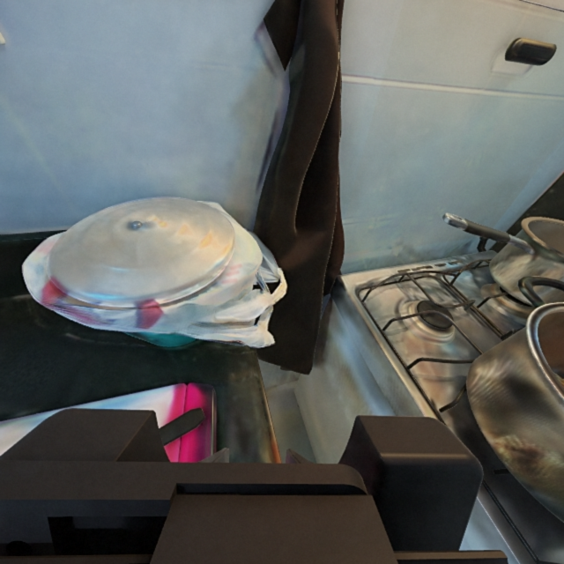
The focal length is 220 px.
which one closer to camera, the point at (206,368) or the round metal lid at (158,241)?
round metal lid at (158,241)

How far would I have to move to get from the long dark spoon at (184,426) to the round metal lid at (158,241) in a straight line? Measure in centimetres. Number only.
19.7

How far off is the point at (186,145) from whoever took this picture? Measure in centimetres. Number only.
30.5

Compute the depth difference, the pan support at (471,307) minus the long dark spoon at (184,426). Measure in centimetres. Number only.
21.2

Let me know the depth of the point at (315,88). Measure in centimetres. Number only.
23.9

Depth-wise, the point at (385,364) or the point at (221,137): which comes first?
point at (221,137)

